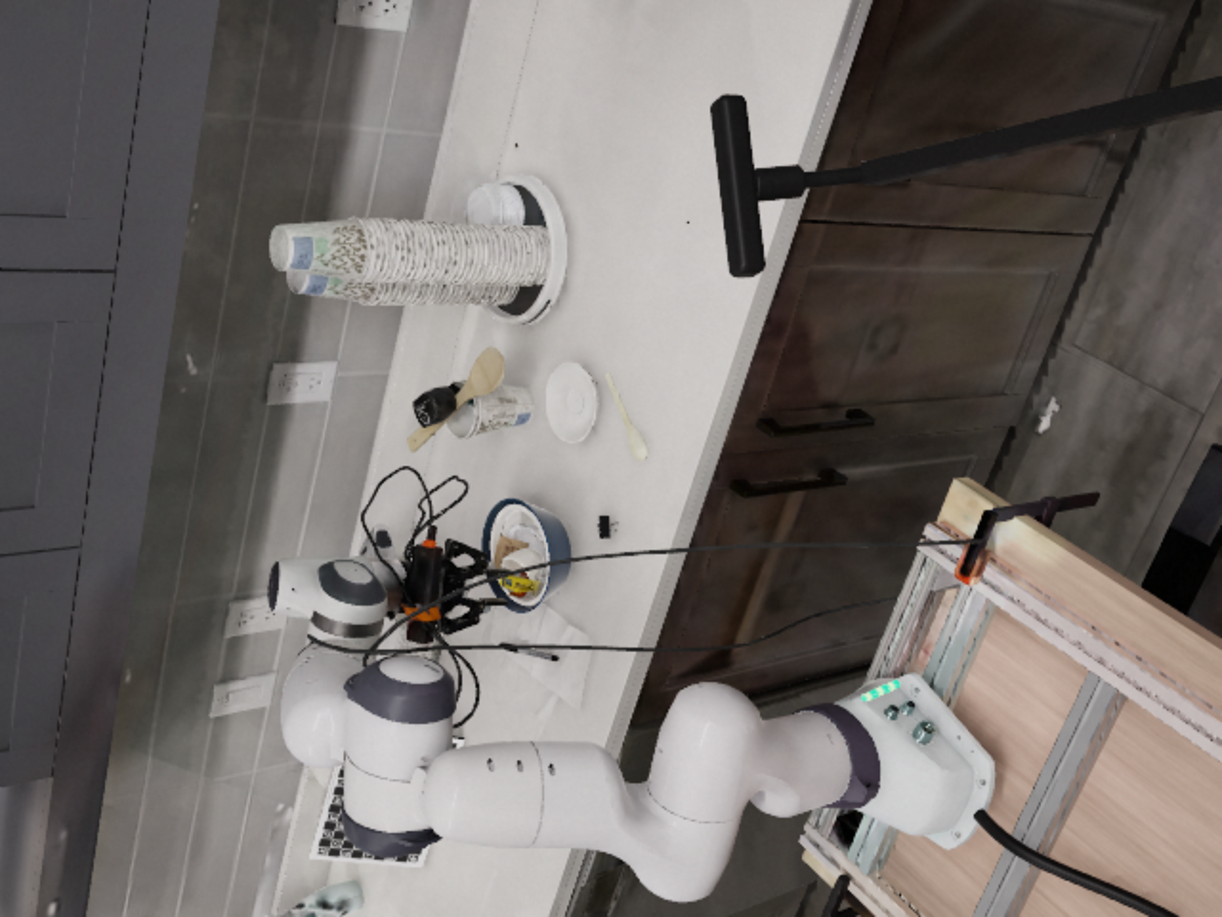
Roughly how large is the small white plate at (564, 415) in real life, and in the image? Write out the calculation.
Physical span ≈ 12.1 cm
Edges: (571, 361), (571, 442)
Span in the image = 442 - 361 = 81 px
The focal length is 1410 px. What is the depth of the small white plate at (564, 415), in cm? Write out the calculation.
Distance = focal length × physical span / span in the image = 1410 × 12.1 / 81 = 210.6 cm
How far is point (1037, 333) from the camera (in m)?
2.302
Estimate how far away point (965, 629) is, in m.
1.691
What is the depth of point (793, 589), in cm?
226.9
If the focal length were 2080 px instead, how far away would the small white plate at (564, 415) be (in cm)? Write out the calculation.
Distance = focal length × physical span / span in the image = 2080 × 12.1 / 81 = 310.7 cm
